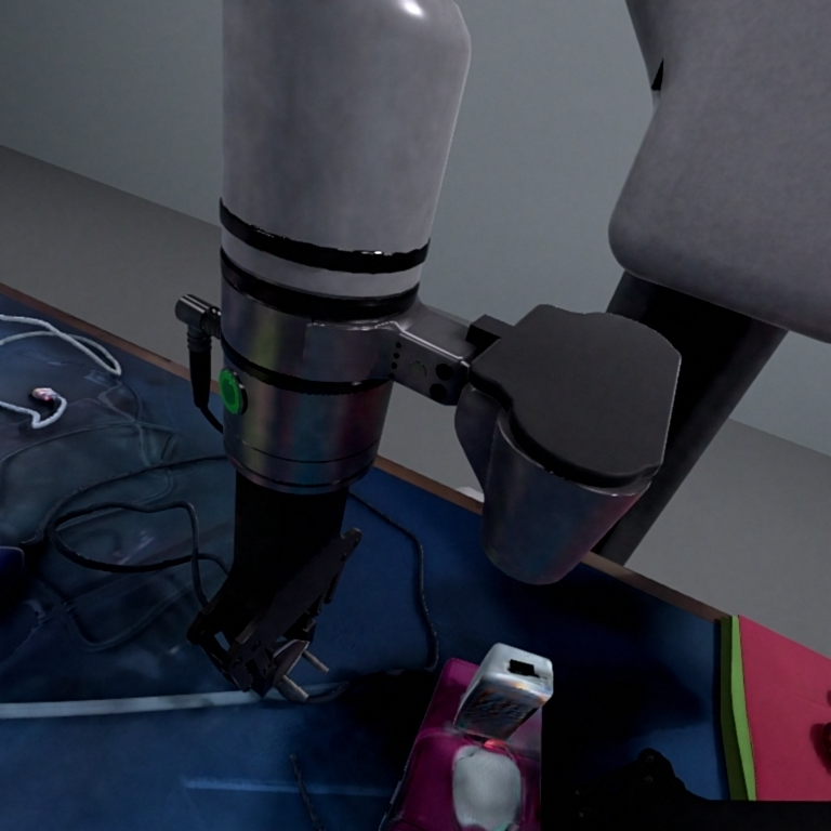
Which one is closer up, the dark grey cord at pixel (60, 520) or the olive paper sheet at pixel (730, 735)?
dark grey cord
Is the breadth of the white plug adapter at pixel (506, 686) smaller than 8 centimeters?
Yes.
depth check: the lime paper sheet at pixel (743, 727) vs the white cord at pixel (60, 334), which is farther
white cord
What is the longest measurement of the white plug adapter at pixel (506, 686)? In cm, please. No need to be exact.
5
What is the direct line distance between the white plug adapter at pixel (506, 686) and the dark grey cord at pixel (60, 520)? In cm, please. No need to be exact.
27
